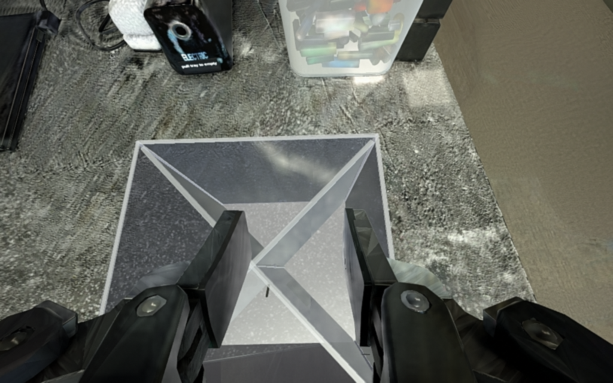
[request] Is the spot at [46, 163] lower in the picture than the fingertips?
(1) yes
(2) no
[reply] (2) no
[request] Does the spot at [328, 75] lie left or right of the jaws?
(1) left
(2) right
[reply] (2) right
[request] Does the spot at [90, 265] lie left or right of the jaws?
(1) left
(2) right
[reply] (1) left
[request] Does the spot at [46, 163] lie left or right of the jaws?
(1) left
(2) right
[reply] (1) left
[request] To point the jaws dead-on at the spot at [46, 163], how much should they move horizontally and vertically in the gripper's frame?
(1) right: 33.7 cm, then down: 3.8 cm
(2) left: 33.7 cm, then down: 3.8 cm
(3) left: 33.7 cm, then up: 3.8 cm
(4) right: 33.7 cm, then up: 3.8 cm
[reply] (2) left: 33.7 cm, then down: 3.8 cm
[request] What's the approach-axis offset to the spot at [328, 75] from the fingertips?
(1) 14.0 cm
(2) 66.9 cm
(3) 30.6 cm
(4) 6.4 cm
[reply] (3) 30.6 cm
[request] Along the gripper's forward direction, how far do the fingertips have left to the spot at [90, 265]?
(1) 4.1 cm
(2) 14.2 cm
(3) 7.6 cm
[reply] (2) 14.2 cm
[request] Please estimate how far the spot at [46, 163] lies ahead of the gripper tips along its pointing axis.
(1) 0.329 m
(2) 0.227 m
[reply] (2) 0.227 m
